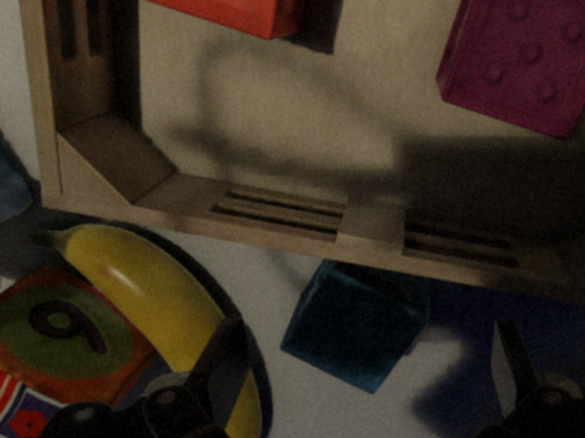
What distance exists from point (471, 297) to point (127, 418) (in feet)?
0.667

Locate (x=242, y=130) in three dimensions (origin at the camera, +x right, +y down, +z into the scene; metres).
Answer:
(-0.020, -0.043, 0.275)

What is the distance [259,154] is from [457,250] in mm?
111

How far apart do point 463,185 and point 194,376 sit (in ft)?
0.555

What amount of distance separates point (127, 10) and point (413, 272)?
17.5cm

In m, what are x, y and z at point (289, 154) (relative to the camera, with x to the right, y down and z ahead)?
(0.003, -0.031, 0.274)

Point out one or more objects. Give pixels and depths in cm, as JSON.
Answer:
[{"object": "magenta toy block", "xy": [530, 27], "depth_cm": 18.4}, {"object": "yellow banana", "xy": [127, 256], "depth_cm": 28.8}, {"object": "blue toy block", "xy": [357, 332], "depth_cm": 25.0}]

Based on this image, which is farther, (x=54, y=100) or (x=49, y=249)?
(x=49, y=249)

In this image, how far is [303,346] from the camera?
25.9 centimetres

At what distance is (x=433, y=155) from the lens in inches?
10.13

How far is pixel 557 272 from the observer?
9.01 inches

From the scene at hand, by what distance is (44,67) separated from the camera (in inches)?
9.09

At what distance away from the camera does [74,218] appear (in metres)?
0.319

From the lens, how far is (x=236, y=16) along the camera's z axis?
205mm

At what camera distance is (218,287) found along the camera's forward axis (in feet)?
1.042

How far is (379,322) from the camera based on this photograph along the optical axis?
0.798 feet
